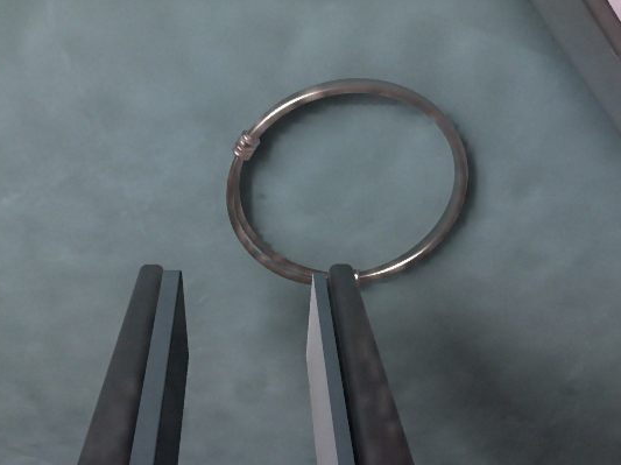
Measured from the camera, the large silver bangle is 10.9 centimeters away.
The distance separating the spot at (242,377) from the fingertips is 5.6 centimeters.
With respect to the gripper tips, the lateral displacement of the large silver bangle is 2.5 centimeters right.
The left/right displacement of the spot at (389,9) relative to the tool tip is 2.5 centimeters right.
The spot at (35,227) sits 5.3 centimeters from the gripper's fingertips.
Depth-wise, along the approach, the spot at (389,9) lies in front of the fingers by 2.8 centimeters.
